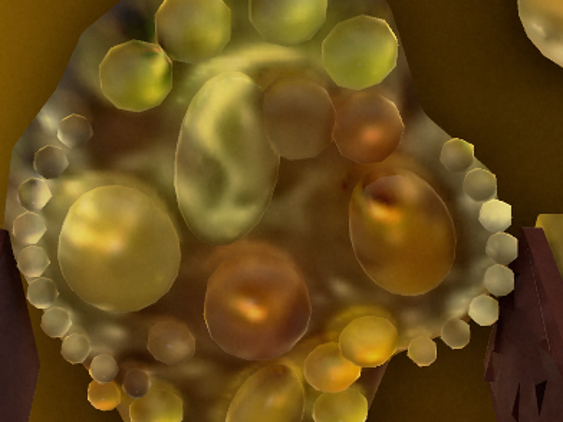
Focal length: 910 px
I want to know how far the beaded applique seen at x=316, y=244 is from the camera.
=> 8.9 centimeters.
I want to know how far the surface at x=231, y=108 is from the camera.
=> 7.6 centimeters.
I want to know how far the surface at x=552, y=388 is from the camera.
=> 8.0 centimeters.
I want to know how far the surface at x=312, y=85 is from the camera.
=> 7.7 centimeters.
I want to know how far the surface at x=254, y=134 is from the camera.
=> 7.8 centimeters.
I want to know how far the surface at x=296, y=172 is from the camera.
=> 8.4 centimeters.
